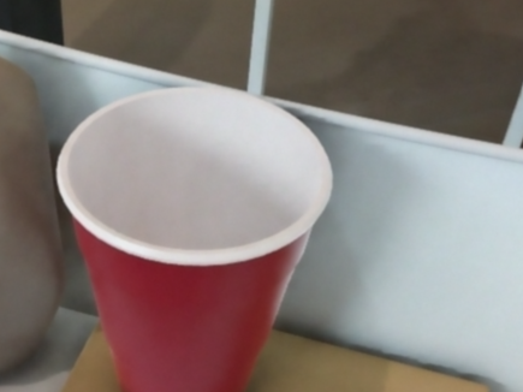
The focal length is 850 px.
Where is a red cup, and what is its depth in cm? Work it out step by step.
Location: (230, 166)
Edges: (168, 88), (253, 370)
Apparent size = sqrt((253 - 168)**2 + (370 - 88)**2) = 295 px
True size ~ 11.3 cm
Depth = focal length * true size / apparent size = 850 * 11.3 / 295 = 32.6 cm
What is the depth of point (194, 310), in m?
0.282
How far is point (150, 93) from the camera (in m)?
0.322
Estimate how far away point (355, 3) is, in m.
1.704
